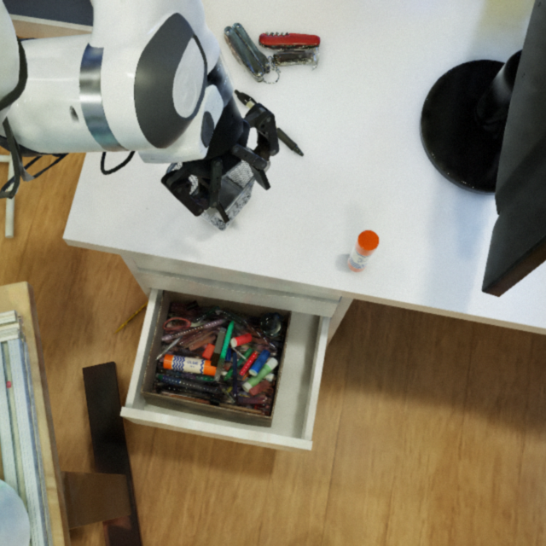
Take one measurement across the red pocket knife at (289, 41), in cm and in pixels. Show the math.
True span ≈ 9.1 cm
Edges: (258, 40), (319, 43)
Span in the image = √((319 − 258)² + (43 − 40)²) = 61 px
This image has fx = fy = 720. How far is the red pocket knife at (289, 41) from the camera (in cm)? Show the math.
Depth = focal length × true span / span in the image = 720 × 9.1 / 61 = 107.4 cm
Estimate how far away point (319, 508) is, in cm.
160.6
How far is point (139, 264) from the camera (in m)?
1.140
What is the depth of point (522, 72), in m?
0.837
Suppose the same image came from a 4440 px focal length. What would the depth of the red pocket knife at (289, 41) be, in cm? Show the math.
Depth = focal length × true span / span in the image = 4440 × 9.1 / 61 = 662.4 cm
